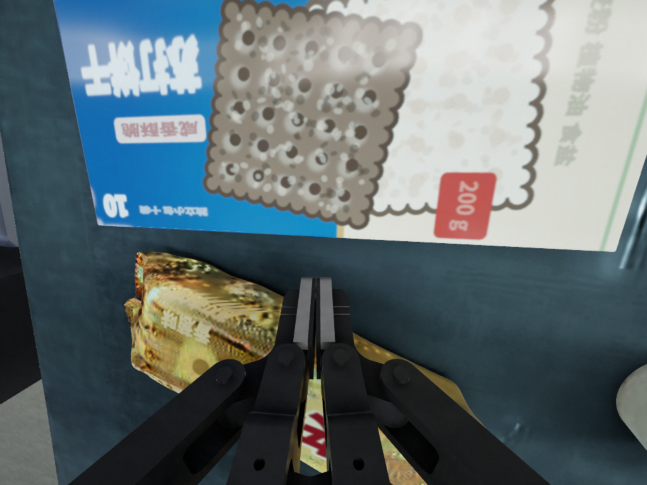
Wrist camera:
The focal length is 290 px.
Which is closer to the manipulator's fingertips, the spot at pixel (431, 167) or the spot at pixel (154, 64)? spot at pixel (431, 167)
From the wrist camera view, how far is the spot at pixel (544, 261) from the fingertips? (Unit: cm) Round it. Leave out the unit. 12
